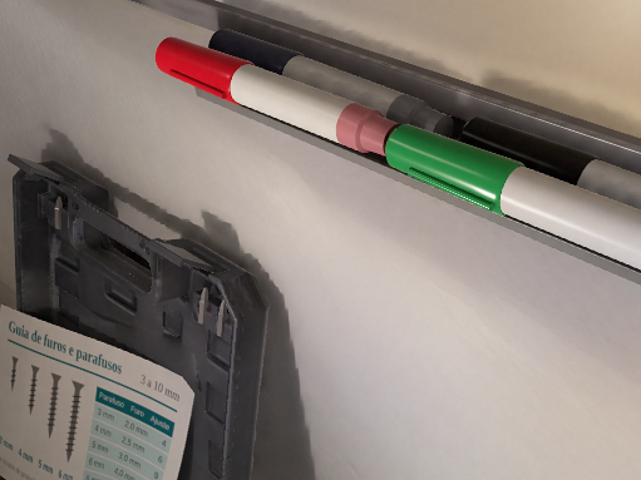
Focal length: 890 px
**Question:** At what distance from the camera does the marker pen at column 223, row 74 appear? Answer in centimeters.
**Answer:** about 36.3 cm

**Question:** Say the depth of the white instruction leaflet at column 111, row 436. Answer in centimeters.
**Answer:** about 65.5 cm

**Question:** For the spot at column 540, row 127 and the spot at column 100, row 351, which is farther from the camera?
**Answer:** the spot at column 100, row 351

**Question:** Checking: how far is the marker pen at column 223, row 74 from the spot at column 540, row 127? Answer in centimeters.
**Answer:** about 13.2 cm

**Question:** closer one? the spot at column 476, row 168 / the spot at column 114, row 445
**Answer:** the spot at column 476, row 168

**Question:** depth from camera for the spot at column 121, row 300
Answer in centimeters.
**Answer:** about 64.9 cm

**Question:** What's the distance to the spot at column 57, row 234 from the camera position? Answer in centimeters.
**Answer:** about 69.4 cm

